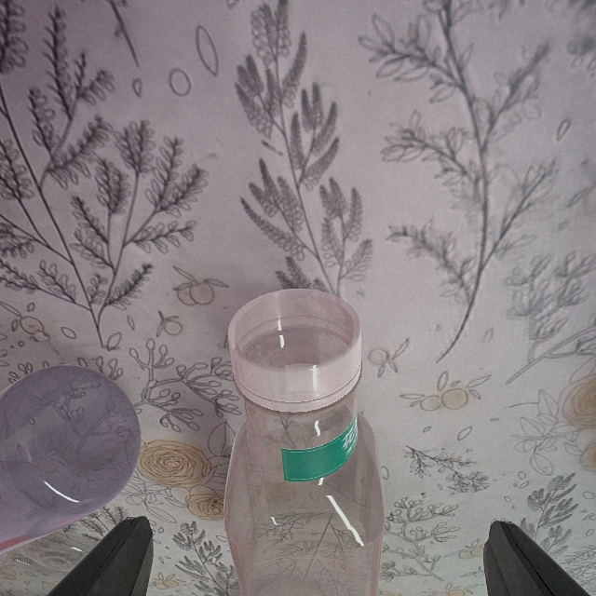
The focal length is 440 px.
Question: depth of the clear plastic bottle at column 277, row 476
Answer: 14.5 cm

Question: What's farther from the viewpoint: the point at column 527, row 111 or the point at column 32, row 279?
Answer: the point at column 32, row 279

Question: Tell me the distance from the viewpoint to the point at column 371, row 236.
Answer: 14.6 cm

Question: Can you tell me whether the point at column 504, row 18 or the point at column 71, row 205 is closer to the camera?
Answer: the point at column 504, row 18

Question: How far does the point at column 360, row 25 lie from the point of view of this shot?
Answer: 11.2 cm

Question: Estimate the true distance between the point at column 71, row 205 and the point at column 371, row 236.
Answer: 9.8 cm

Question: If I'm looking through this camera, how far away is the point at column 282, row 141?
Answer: 12.9 cm

